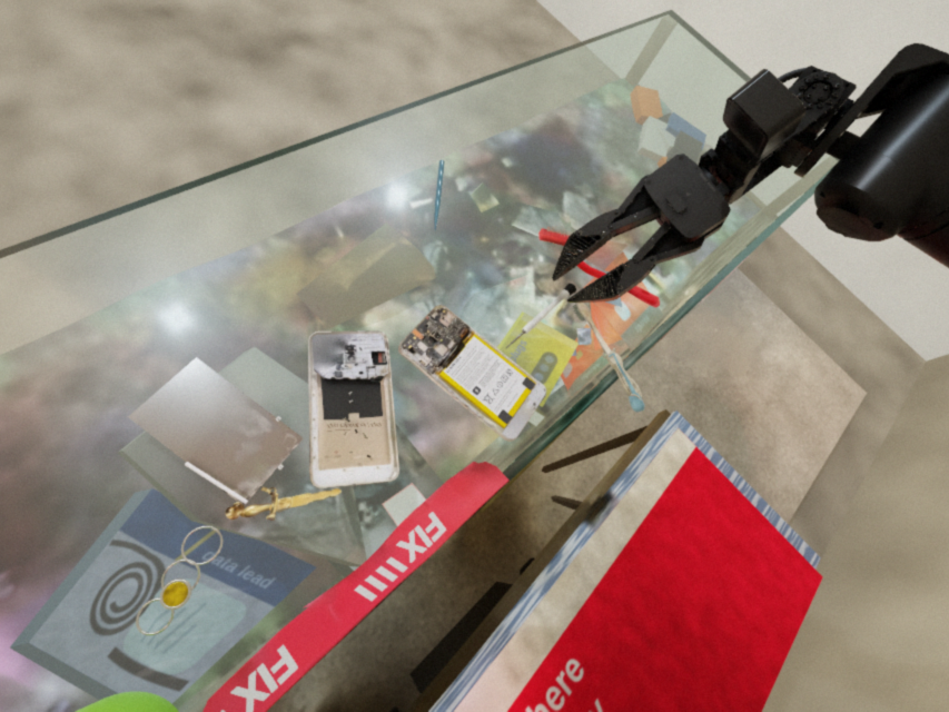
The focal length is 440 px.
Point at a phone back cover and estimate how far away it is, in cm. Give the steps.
Pixel: (328, 431)
Endpoints: (309, 410), (393, 408)
Span in the image = sqrt((393 - 309)^2 + (410 - 408)^2) = 84 px
Actual span: about 8.0 cm
Distance = focal length * actual span / span in the image = 440 * 8.0 / 84 = 41.9 cm
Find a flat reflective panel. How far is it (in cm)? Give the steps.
Pixel: (250, 451)
Endpoints: (160, 389), (274, 471)
Span in the image = sqrt((274 - 160)^2 + (471 - 389)^2) = 140 px
Actual span: about 12.8 cm
Distance = focal length * actual span / span in the image = 440 * 12.8 / 140 = 40.2 cm
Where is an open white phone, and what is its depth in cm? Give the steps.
Pixel: (443, 339)
Endpoints: (416, 326), (519, 408)
Span in the image = sqrt((519 - 416)^2 + (408 - 326)^2) = 132 px
Actual span: about 14.1 cm
Distance = focal length * actual span / span in the image = 440 * 14.1 / 132 = 47.0 cm
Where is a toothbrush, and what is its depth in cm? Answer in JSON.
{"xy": [581, 308], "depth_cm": 52.4}
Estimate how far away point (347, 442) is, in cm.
41.4
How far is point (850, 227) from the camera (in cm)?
40.2
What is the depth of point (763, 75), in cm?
32.3
